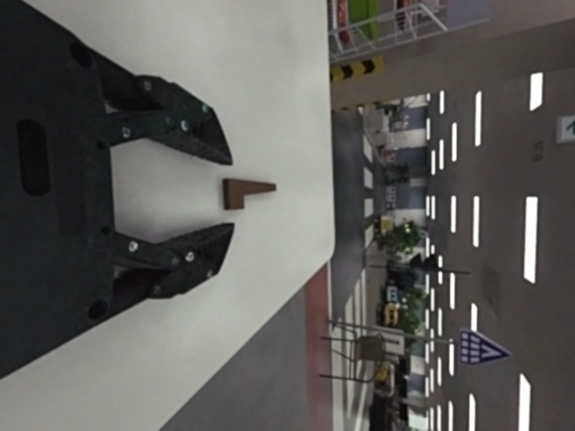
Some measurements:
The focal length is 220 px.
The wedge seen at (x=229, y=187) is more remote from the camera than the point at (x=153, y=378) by 1.9 inches.
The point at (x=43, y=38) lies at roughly 2.2 inches from the camera.
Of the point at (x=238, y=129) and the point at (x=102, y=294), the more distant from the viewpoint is the point at (x=238, y=129).
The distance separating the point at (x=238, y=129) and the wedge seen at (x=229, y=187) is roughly 2.5 inches.
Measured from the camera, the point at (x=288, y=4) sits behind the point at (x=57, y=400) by 7.7 inches.
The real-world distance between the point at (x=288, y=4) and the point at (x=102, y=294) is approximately 15.9 inches.
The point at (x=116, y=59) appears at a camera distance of 5.3 inches.
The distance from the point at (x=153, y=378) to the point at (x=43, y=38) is 6.9 inches.
